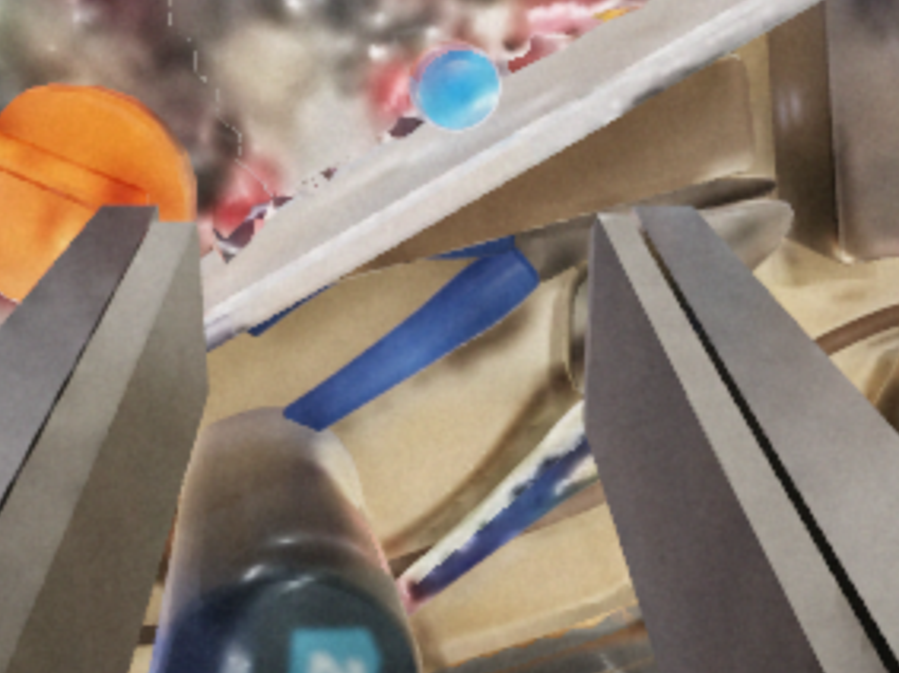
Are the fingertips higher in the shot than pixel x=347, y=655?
Yes.
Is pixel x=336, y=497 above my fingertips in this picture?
No.
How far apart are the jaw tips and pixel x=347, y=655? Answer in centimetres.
The gap is 11cm.
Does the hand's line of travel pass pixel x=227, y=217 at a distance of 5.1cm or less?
Yes
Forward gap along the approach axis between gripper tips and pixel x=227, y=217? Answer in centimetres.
That'd be 6cm.
